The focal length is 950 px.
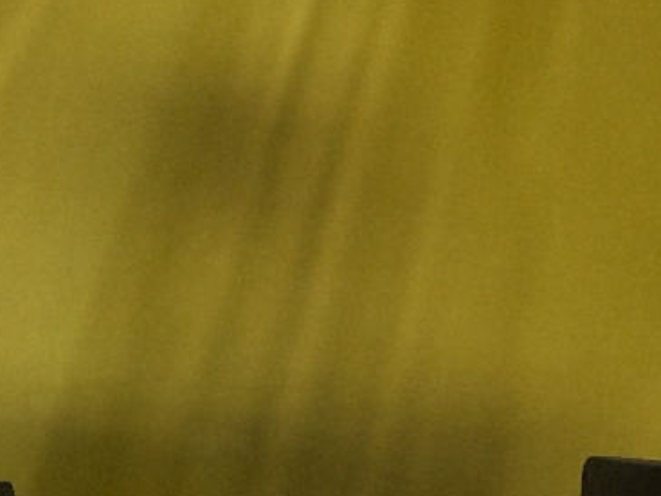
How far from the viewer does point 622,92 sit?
7.97 inches

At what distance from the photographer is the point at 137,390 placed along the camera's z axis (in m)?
0.18

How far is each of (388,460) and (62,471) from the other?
5.9 centimetres

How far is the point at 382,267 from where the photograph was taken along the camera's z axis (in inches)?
7.34

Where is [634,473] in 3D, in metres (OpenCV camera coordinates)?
(0.024, 0.018, 0.078)

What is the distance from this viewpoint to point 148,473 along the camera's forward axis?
171 millimetres

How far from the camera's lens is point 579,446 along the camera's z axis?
176mm

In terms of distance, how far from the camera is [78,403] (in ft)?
0.57

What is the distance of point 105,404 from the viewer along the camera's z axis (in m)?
0.17

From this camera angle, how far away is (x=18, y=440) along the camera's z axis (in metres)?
0.17

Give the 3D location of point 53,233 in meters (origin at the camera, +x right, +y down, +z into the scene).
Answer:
(-0.055, -0.003, 0.186)

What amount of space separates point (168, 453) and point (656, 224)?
0.10 meters

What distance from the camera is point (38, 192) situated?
18.9 cm

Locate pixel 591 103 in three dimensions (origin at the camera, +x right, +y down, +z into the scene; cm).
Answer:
(5.5, -3.0, 20.1)

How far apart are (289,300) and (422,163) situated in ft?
0.13
